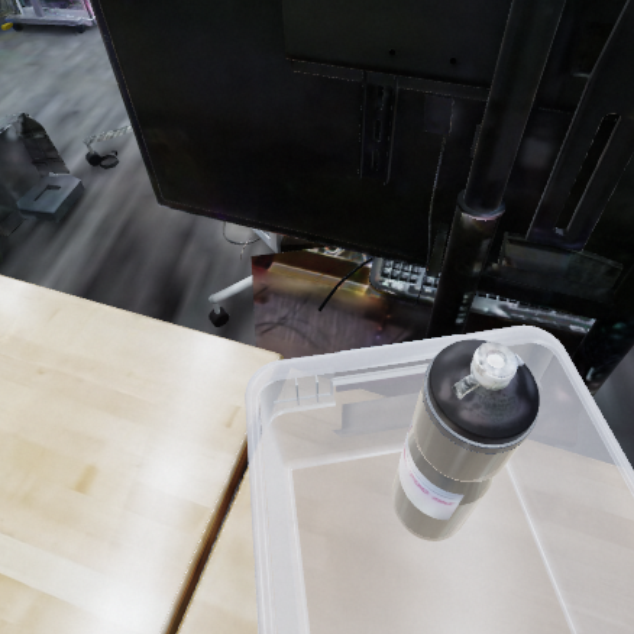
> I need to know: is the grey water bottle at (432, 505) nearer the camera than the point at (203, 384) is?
yes
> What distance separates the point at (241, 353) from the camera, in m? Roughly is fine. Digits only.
0.61
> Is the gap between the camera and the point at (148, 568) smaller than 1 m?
yes
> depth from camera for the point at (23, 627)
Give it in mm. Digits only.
470
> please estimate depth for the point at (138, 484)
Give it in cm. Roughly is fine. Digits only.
53
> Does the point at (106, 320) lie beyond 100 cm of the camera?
no
